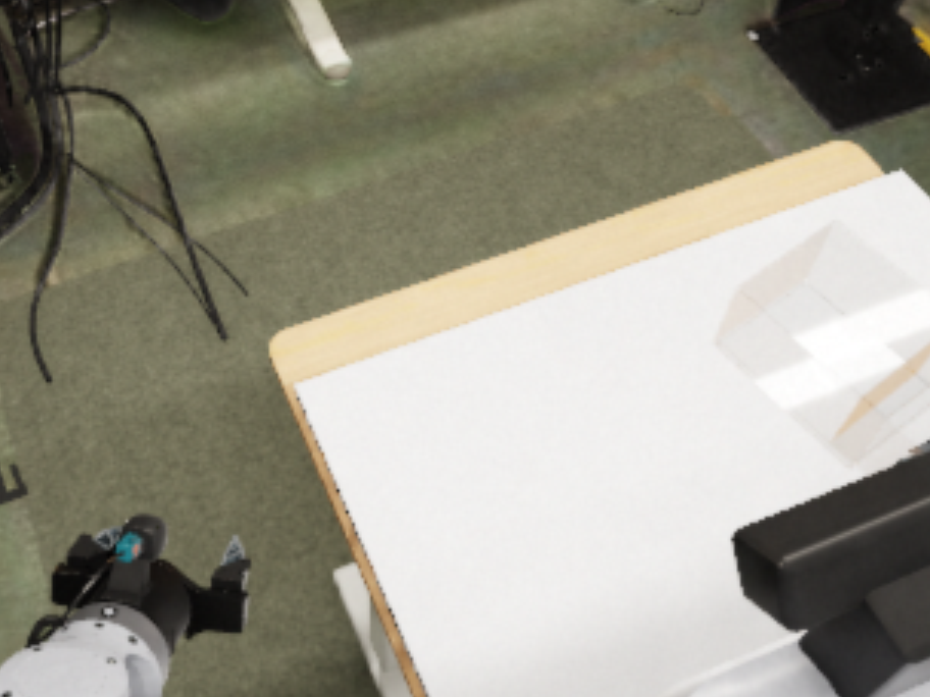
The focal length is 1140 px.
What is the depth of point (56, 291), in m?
2.204
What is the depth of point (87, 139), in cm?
245.0
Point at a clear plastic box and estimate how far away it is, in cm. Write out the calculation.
Pixel: (833, 334)
Edges: (792, 418), (914, 279)
Apparent size = sqrt((914 - 792)**2 + (418 - 279)**2) = 185 px
Real size ~ 18.8 cm
Distance from the camera = focal length * real size / apparent size = 1140 * 18.8 / 185 = 115.8 cm
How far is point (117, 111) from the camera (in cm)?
249.7
